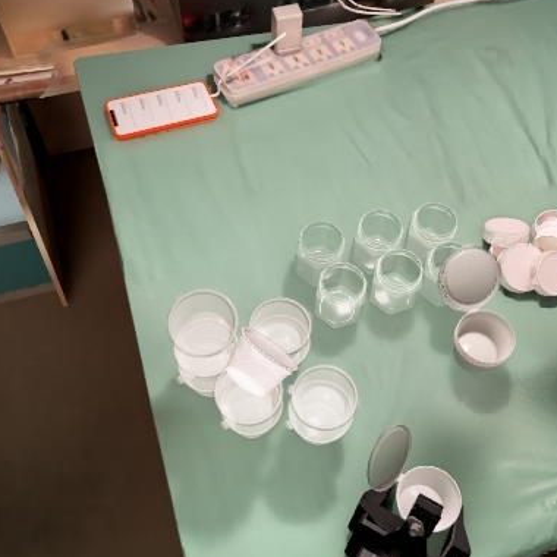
Can you tell if the phone at (145, 110) is more than 200 cm away from the camera? Return a boolean. False
If I'm looking through this camera, how far away is the screw cap at (548, 276)? Answer in a sentence. The camera is 87.4 cm from the screw cap at (548, 276).
At what distance from the camera does the white power strip at (321, 53) appear? Tell me briefly. Approximately 105.3 cm.
Which is closest to the camera between the plastic container at (257, 353) and the clear jar at (396, 273)? Answer in a sentence. The plastic container is nearer.
